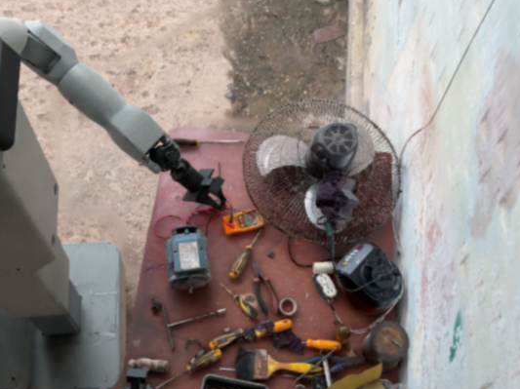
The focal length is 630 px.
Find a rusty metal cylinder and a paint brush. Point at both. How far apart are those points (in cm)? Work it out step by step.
Rusty metal cylinder: at (380, 344), depth ≈ 152.4 cm
Paint brush: at (244, 364), depth ≈ 156.1 cm
Difference across the image ≈ 33.8 cm
Depth difference = 156.1 - 152.4 = 3.7 cm
Straight-line distance = sqrt(difference across the image^2 + depth difference^2) = sqrt(33.8^2 + 3.7^2) = 34.0 cm
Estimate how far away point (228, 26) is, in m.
2.942
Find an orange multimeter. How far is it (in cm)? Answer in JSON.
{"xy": [234, 222], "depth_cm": 171.2}
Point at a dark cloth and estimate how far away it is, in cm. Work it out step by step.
Position in the image: (293, 342)
Edges: (274, 337), (305, 346)
Size in pixels = sqrt((305 - 274)^2 + (346 - 337)^2) = 32 px
Physical size ≈ 8.3 cm
Depth = focal length * physical size / size in pixels = 630 * 8.3 / 32 = 163.4 cm
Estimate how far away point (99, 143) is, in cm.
260.1
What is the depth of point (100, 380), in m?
1.966
